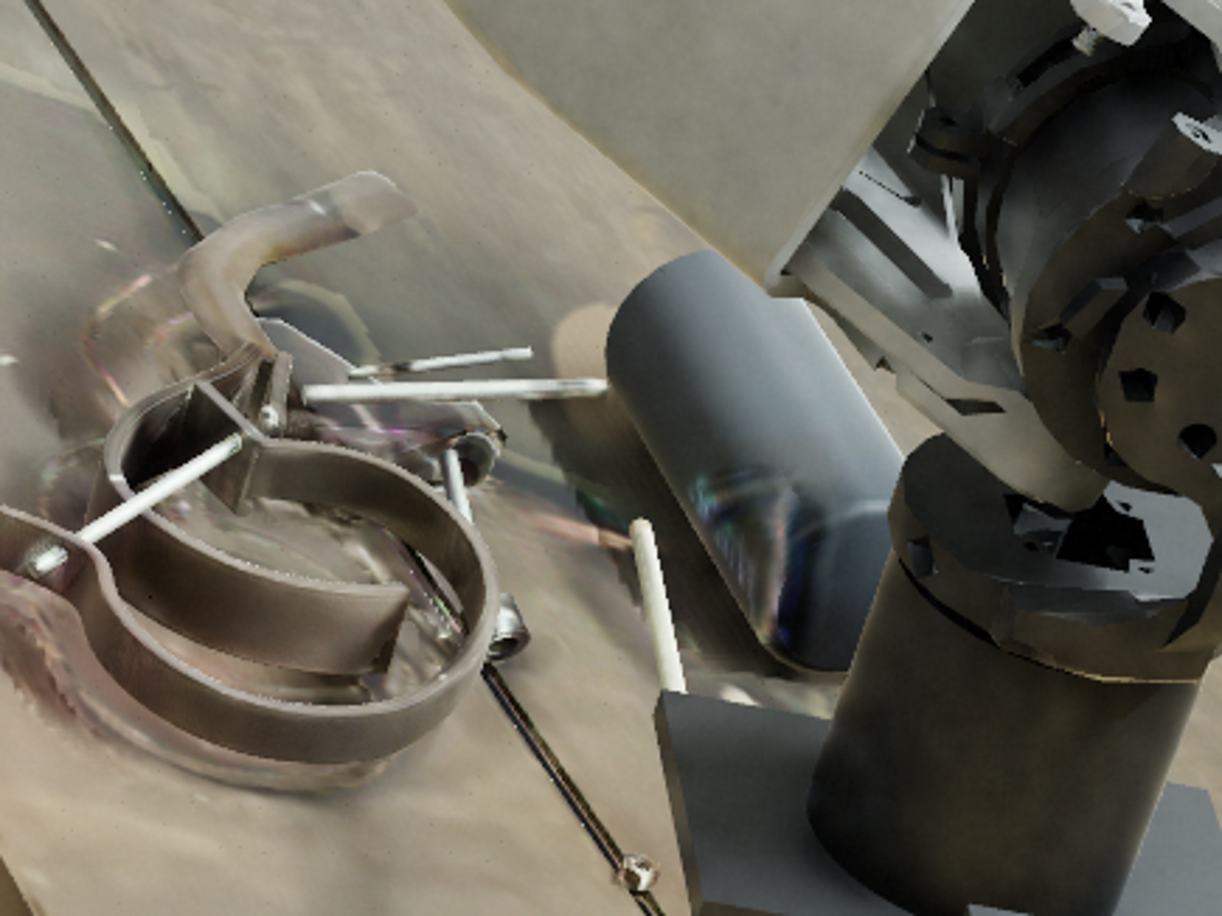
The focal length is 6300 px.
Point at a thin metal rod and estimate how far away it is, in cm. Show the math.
Location: (330, 397)
Opposite edges: (303, 395), (606, 387)
Apparent size = sqrt((606 - 303)^2 + (395 - 387)^2) = 303 px
Actual size ≈ 7.2 cm
Distance from the camera = focal length * actual size / apparent size = 6300 * 7.2 / 303 = 149.7 cm
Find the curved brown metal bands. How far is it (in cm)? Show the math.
Location: (254, 366)
Opposite edges: (192, 376), (504, 660)
Apparent size = sqrt((504 - 192)^2 + (660 - 376)^2) = 422 px
Actual size ≈ 9.7 cm
Distance from the camera = focal length * actual size / apparent size = 6300 * 9.7 / 422 = 144.8 cm
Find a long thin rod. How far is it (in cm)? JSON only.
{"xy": [647, 554], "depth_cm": 134.8}
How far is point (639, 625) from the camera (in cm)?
149.4
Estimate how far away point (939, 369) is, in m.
1.040
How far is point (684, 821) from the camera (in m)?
1.073
